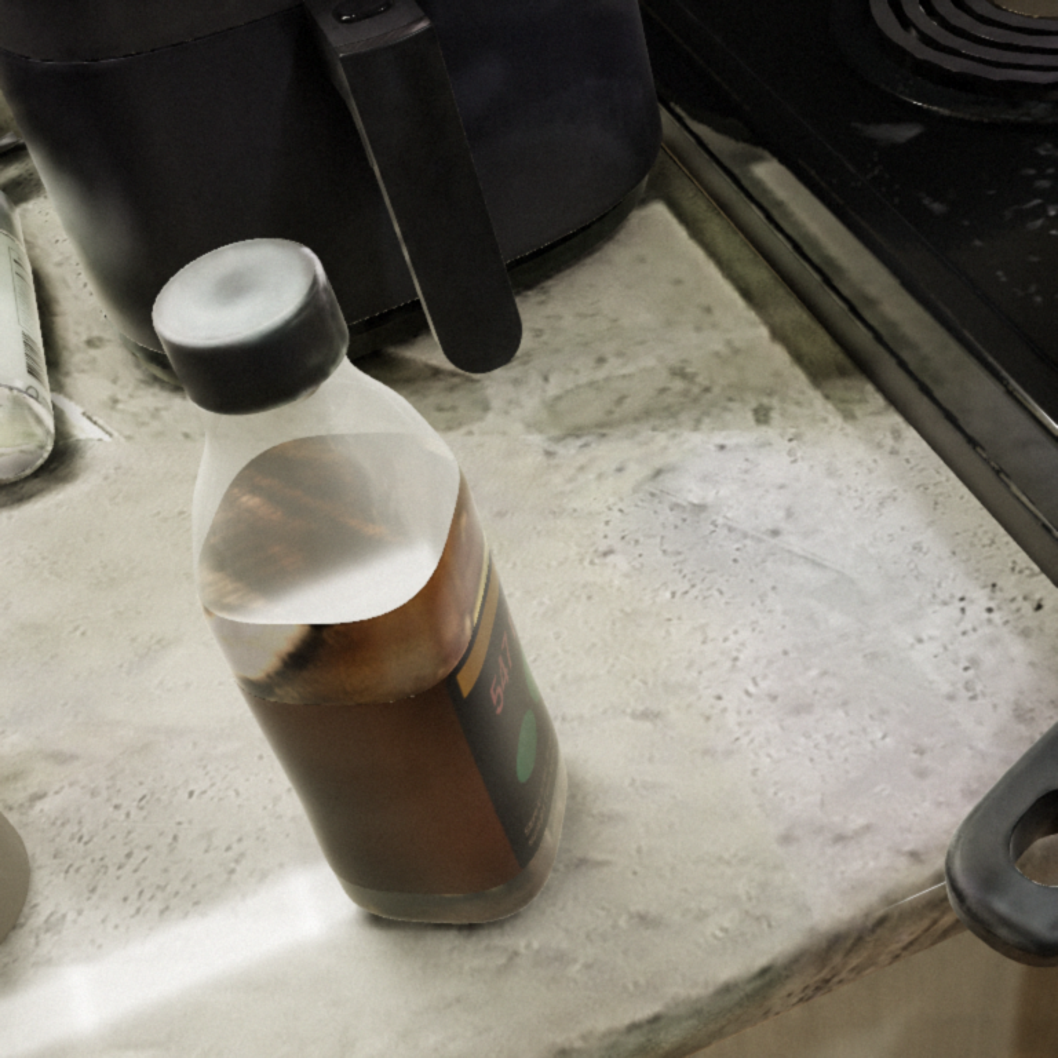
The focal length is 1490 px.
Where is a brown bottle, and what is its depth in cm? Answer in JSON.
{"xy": [420, 794], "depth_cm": 38.8}
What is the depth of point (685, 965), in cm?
42.0
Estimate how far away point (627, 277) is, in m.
0.64
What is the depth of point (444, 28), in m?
0.55
